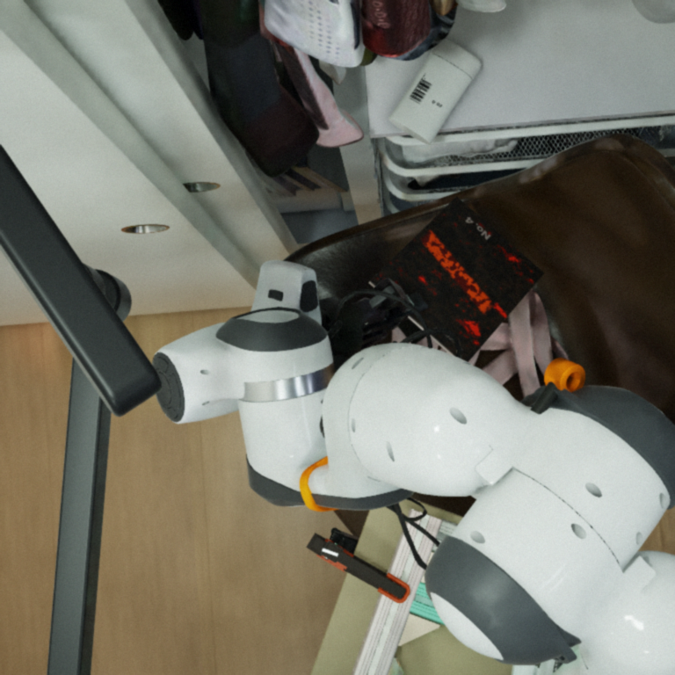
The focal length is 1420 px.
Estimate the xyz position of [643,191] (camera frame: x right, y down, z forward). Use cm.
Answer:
(37.2, -17.8, 172.4)

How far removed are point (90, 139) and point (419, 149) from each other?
84.3cm

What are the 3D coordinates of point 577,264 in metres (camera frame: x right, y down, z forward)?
(0.328, -0.101, 1.947)

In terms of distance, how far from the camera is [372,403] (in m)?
1.05

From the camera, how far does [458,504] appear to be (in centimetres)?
202.3

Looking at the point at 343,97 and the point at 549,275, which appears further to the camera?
the point at 549,275

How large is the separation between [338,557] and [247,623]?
3.221ft

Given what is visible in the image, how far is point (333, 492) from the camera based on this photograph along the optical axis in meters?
1.20

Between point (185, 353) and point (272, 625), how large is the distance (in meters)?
1.27

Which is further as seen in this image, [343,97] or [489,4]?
[343,97]

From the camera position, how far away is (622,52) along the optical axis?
1.66m

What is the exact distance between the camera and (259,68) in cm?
131.5

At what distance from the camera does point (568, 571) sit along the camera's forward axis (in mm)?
962

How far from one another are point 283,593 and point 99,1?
1.69 m

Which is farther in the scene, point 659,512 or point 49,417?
point 49,417

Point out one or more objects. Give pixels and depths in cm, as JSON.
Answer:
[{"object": "white cylindrical container", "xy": [441, 71], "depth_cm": 163.1}, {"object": "pink shirt", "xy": [344, 132], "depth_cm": 154.9}, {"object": "basket drawer", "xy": [394, 162], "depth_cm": 194.5}]

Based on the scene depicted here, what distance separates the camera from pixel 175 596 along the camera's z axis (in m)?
2.52

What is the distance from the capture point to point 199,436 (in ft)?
8.32
